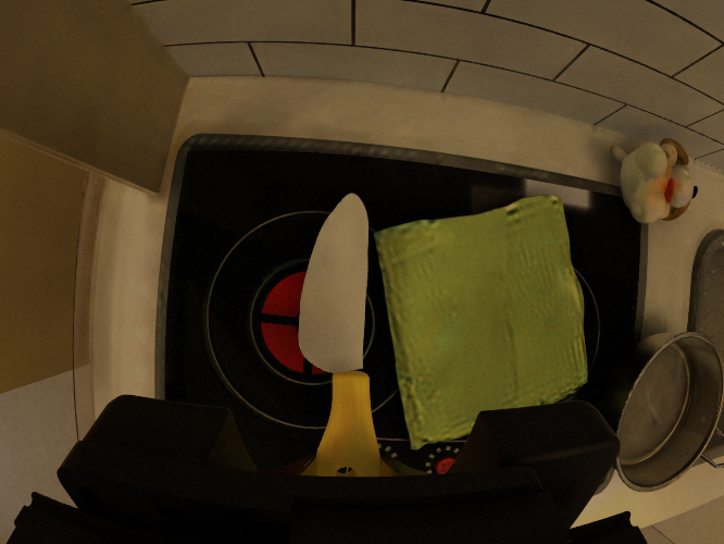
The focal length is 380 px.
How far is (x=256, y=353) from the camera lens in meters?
0.182

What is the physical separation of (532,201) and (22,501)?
68.00 inches

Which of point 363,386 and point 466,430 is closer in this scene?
point 363,386

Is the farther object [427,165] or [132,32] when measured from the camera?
[427,165]

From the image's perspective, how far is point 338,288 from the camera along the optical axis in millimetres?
149

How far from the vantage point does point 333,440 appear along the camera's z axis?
0.141m

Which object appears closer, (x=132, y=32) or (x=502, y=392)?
(x=132, y=32)

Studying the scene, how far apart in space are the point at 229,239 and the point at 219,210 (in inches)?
0.64

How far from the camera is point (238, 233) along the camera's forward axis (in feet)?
0.597

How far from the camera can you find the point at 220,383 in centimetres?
18.1

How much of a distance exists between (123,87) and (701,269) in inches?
13.67

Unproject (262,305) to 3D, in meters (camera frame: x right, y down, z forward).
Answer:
(-0.048, 0.016, 0.182)

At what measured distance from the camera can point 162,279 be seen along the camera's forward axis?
0.181 m

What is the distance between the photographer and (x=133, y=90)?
0.137 meters

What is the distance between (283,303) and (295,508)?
15.1 centimetres

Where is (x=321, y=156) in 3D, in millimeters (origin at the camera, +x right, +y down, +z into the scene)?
(-20, -57, 183)

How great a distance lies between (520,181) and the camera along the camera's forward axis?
186 mm
